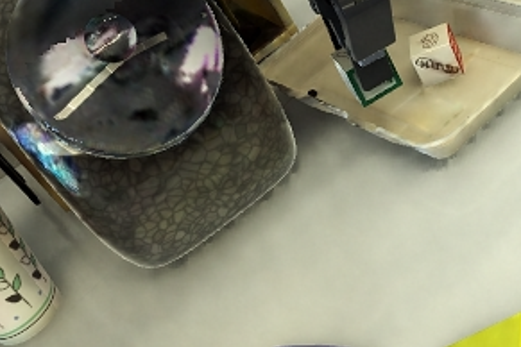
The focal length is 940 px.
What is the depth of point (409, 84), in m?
0.70
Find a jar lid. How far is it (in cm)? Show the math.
Position in the image: (145, 43)
Endpoints: (9, 75), (221, 44)
Size in pixels = √((221 - 9)² + (75 - 44)²) = 214 px
Real size ≈ 12.7 cm
Distance = focal length × real size / size in pixels = 940 × 12.7 / 214 = 55.8 cm
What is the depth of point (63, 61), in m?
0.56
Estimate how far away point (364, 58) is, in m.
0.54
